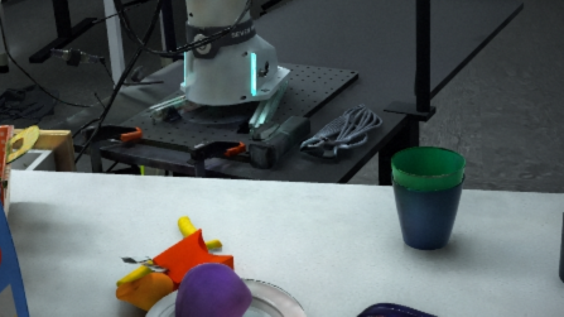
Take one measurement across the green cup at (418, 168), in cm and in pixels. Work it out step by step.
Physical size ≈ 7.5 cm
Endpoints: (392, 168), (464, 168)
Size in pixels = 464 - 392 = 72 px
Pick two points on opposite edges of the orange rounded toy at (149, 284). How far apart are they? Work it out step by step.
Physical size ≈ 5.1 cm
Endpoints: (125, 282), (172, 286)
Size in pixels = √((172 - 125)² + (286 - 282)²) = 47 px
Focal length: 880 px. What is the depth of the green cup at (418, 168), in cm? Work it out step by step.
Depth = focal length · physical size / size in pixels = 880 · 7.5 / 72 = 91.7 cm
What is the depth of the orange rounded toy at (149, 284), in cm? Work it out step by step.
Depth = focal length · physical size / size in pixels = 880 · 5.1 / 47 = 95.5 cm
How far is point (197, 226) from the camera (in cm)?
105.8
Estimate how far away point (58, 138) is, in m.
1.472
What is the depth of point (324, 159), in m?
1.456
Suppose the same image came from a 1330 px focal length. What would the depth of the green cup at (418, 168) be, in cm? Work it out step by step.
Depth = focal length · physical size / size in pixels = 1330 · 7.5 / 72 = 138.5 cm
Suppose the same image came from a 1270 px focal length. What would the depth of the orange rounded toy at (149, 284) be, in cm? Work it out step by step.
Depth = focal length · physical size / size in pixels = 1270 · 5.1 / 47 = 137.8 cm
